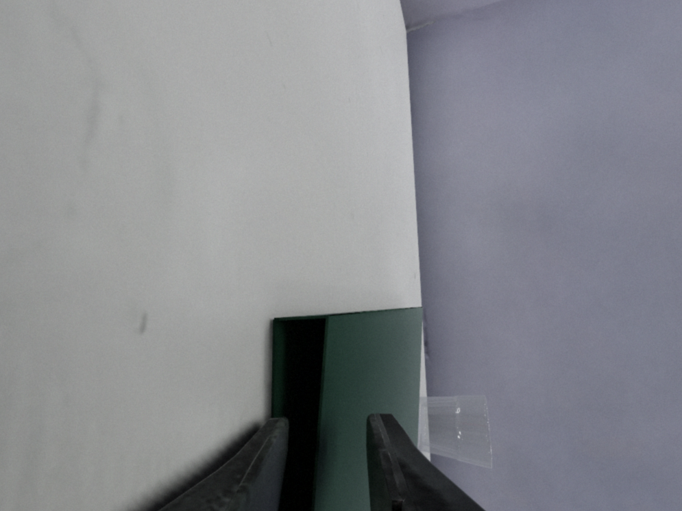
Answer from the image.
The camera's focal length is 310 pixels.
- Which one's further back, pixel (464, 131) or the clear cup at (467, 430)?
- It would be pixel (464, 131).
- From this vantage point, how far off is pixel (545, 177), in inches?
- The camera is 23.0 in from pixel (545, 177).
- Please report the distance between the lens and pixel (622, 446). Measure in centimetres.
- The depth is 49.6 cm.
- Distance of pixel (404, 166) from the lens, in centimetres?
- About 49.5 cm from the camera.
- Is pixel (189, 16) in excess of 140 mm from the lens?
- no
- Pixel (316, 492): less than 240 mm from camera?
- yes
